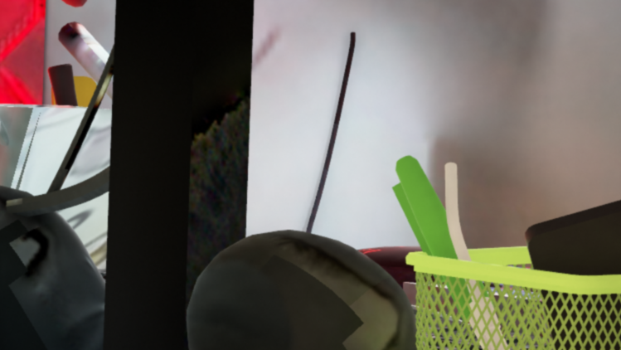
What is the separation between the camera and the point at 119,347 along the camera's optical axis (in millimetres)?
753

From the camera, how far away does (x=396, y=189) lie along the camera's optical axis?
626 mm

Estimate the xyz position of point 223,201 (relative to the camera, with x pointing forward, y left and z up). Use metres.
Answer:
(0.725, 0.030, -0.009)

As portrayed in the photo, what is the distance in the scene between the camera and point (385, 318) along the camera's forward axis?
0.653 metres

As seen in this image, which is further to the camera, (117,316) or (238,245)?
(117,316)

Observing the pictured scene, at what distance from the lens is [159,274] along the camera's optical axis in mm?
732

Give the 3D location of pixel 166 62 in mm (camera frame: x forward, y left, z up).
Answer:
(728, 50, 39)

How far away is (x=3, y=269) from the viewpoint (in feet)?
2.643

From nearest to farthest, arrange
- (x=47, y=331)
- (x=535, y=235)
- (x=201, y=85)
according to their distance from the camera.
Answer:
(x=535, y=235)
(x=201, y=85)
(x=47, y=331)

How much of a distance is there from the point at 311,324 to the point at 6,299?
0.201 m

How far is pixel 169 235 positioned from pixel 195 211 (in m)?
0.015

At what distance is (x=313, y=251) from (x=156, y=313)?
0.094m

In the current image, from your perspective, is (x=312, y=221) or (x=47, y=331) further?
(x=312, y=221)

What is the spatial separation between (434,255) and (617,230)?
6.1cm

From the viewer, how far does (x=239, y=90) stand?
2.382ft

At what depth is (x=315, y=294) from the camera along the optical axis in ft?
2.129

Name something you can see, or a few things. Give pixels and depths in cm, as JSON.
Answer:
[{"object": "green mesh basket", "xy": [481, 264], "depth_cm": 59.1}, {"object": "dark cord", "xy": [351, 55], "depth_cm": 164.0}, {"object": "bent beige straw", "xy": [453, 192], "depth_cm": 62.1}]

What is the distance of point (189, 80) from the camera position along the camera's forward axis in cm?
71.7
